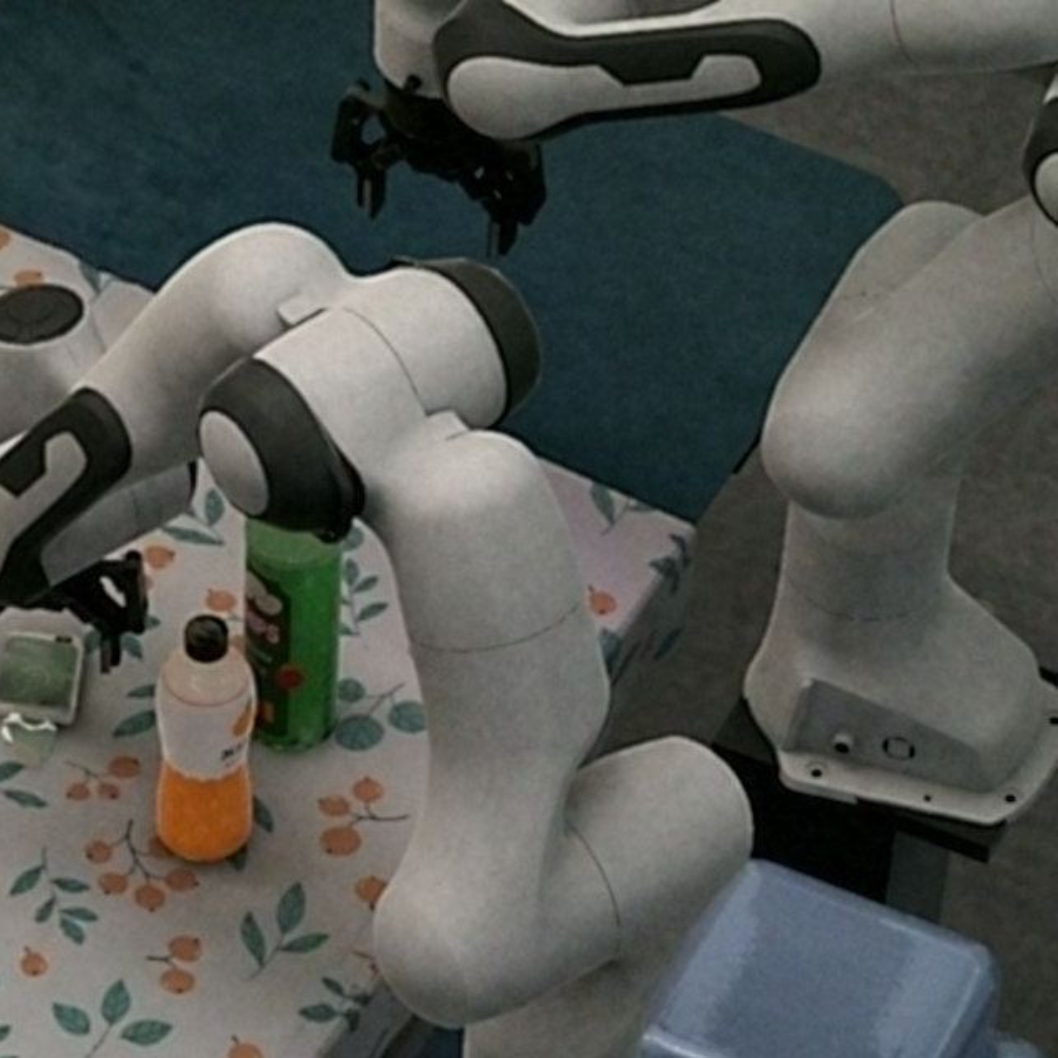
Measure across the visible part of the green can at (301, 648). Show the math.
Physical size ≈ 6.5 cm
Edge pixels: (243, 647), (339, 649)
Apparent size = sqrt((339 - 243)^2 + (649 - 647)^2) = 96 px
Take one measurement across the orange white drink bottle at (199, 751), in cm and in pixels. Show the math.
Physical size ≈ 5.6 cm
Edge pixels: (162, 751), (246, 751)
Apparent size = 246 - 162 = 84 px
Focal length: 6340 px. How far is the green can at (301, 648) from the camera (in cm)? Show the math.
Distance = focal length * physical size / apparent size = 6340 * 6.5 / 96 = 429.3 cm
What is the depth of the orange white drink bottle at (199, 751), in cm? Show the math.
Distance = focal length * physical size / apparent size = 6340 * 5.6 / 84 = 422.7 cm
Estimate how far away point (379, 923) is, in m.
3.81
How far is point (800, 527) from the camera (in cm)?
423.4
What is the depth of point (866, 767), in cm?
434.4
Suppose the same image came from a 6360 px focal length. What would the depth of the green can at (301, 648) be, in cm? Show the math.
Distance = focal length * physical size / apparent size = 6360 * 6.5 / 96 = 430.6 cm
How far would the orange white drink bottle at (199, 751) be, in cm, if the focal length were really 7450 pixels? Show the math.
Distance = focal length * physical size / apparent size = 7450 * 5.6 / 84 = 496.7 cm
